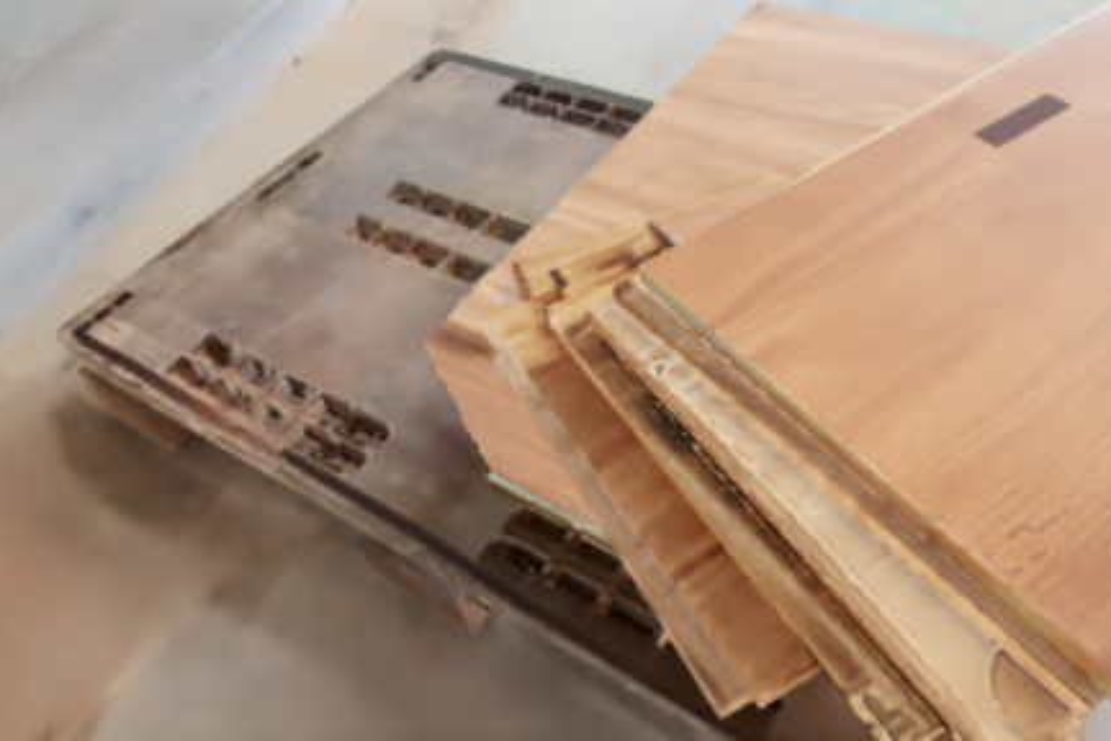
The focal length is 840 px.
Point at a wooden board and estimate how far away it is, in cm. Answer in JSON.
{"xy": [693, 358], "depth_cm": 49.8}
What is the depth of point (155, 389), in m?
1.002
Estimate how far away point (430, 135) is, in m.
1.317
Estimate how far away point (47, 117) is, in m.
1.743
